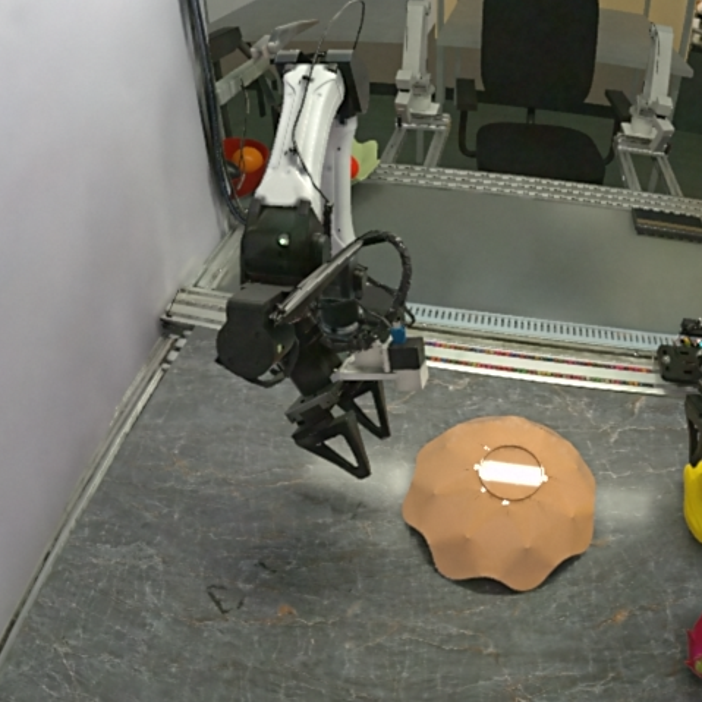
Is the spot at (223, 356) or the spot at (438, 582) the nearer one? the spot at (223, 356)
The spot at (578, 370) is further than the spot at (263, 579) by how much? 0.180m
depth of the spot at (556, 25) 1.675m
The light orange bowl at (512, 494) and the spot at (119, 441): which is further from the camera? the spot at (119, 441)
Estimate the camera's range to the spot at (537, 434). 0.657m
